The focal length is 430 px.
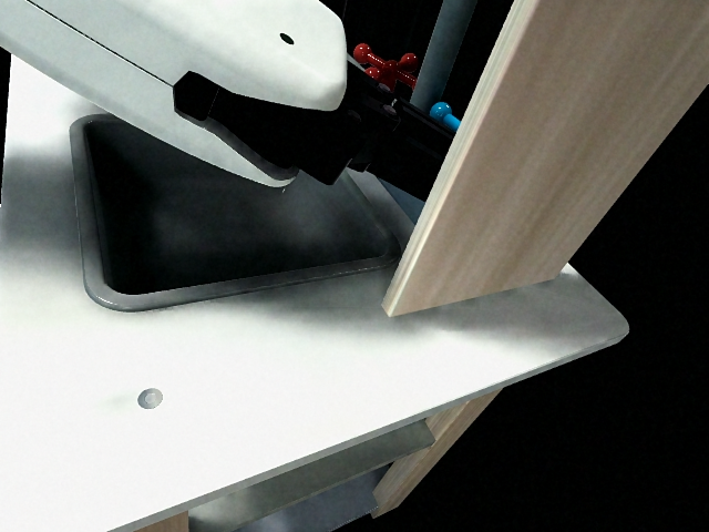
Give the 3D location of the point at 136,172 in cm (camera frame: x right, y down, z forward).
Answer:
(-14.7, -6.3, 29.4)

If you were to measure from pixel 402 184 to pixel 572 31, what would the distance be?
0.300 feet

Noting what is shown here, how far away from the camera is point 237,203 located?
32.8cm

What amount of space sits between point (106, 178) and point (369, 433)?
24.0 centimetres

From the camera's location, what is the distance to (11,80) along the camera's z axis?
27.5 centimetres

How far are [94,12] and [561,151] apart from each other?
0.534 ft

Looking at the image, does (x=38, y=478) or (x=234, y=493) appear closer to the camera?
(x=38, y=478)

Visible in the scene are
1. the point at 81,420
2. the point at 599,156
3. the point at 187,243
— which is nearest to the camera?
the point at 81,420

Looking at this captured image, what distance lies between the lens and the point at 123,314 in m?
0.174

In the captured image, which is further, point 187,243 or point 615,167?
point 187,243

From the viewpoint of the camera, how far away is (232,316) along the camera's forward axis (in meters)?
0.186

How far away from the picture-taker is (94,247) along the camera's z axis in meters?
0.190

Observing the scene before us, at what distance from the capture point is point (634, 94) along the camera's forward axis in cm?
16.7

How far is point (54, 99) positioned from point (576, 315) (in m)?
0.340

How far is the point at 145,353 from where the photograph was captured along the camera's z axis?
0.164 m

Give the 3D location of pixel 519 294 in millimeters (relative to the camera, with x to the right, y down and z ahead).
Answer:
(93, 16, 245)

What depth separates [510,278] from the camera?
0.773ft

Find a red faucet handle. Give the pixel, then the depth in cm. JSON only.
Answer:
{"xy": [365, 55], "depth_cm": 29.4}
